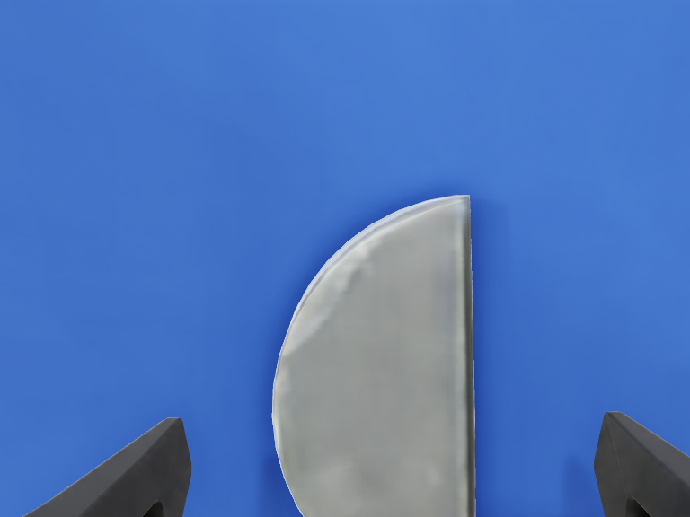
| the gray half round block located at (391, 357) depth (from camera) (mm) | 142 |
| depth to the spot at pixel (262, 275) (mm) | 163 |
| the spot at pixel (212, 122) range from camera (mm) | 161 |
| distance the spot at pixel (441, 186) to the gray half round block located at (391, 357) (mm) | 49 |
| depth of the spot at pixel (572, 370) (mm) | 163 |
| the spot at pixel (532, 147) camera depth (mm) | 160 |
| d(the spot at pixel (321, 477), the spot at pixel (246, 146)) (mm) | 87 |
